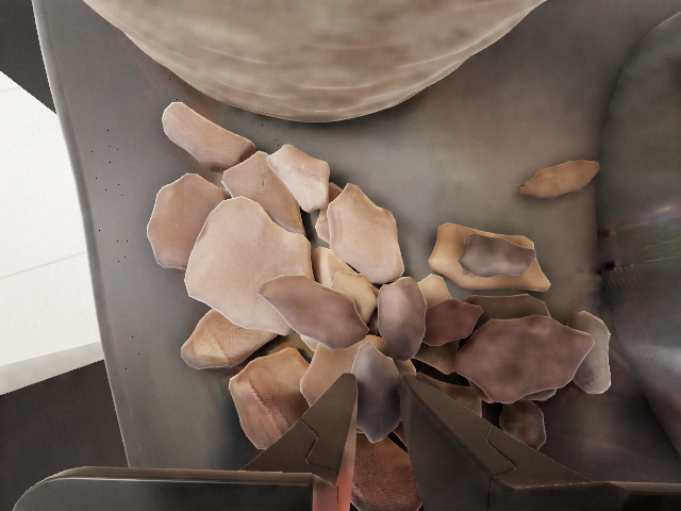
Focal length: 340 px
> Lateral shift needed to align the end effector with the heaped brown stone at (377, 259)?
right by 0.003 m
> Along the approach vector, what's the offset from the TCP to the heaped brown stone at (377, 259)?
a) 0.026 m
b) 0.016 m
a
